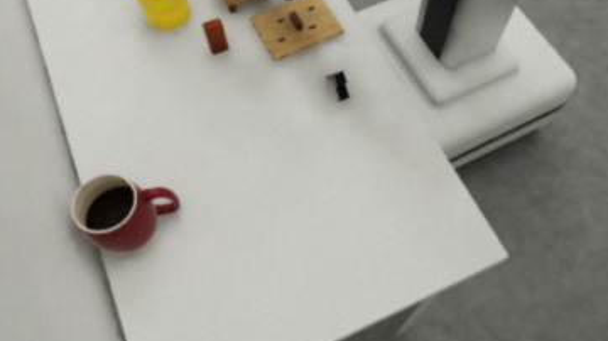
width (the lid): 12.6 cm.
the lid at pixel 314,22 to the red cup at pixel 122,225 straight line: 44.4 cm.
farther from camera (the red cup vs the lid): The lid.
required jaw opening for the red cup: 10.5 cm.
